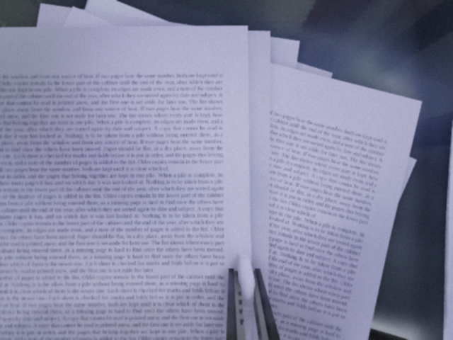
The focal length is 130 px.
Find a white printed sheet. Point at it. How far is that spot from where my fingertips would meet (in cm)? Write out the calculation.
Where the fingertips would meet: at (244, 275), depth ≈ 9.4 cm
White printed sheet: at (261, 185), depth ≈ 10.0 cm
Ahead = object depth − fingertip depth = 10.0 − 9.4 = 0.6 cm
Right of the fingertips ≈ 1.4 cm
Down from the fingertips ≈ -6.3 cm
Total distance = √(ahead² + right² + down²) = √(0.6² + 1.4² + (-6.3)²) = 6.5 cm
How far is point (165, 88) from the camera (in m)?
0.10
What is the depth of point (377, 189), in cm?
10.2
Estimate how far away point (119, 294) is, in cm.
9.7
